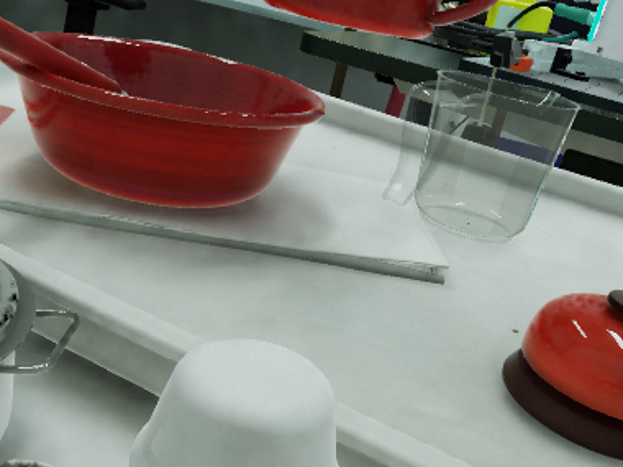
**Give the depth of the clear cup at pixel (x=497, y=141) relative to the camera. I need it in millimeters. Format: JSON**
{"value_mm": 410}

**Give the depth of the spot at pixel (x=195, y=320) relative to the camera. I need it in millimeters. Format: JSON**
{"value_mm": 278}

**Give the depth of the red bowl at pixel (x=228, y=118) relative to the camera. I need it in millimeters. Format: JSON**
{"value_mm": 328}

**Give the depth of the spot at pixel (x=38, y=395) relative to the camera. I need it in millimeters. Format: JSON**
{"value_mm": 224}

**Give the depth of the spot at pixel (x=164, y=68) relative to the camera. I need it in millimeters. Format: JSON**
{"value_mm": 461}

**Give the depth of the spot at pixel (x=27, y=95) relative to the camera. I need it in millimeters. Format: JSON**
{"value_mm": 354}

